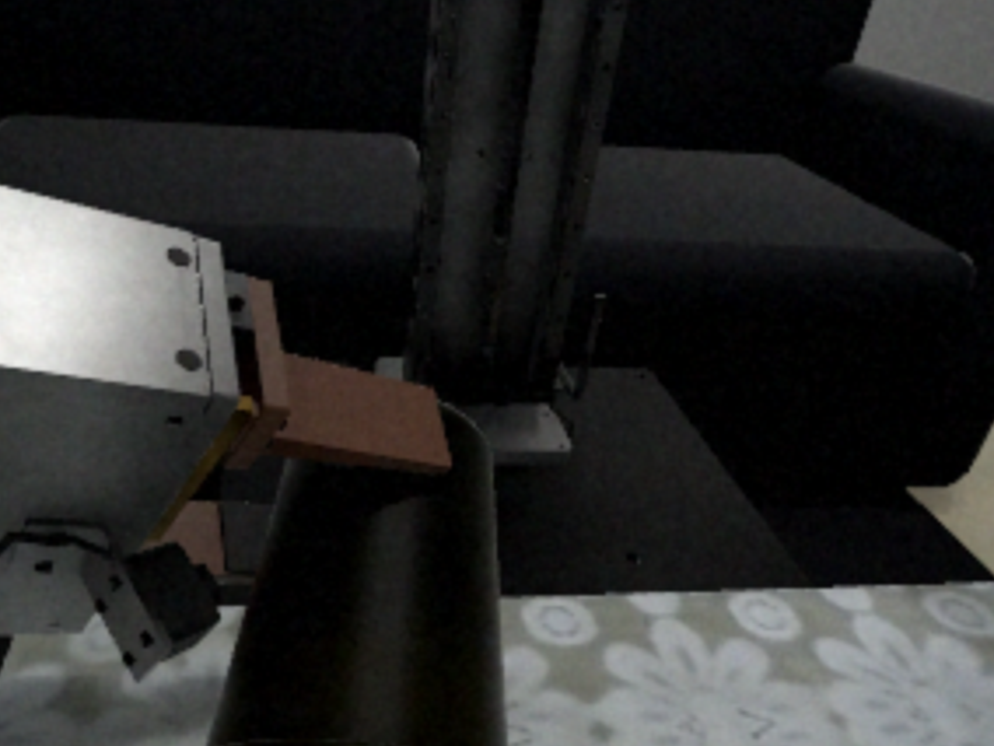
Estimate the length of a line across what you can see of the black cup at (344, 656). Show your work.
Real size ~ 7.3 cm
Opposite edges: (231, 662), (503, 649)
Size in pixels = sqrt((503 - 231)**2 + (662 - 649)**2) = 272 px
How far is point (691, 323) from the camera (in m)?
1.20
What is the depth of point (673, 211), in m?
1.27
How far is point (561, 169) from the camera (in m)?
0.72
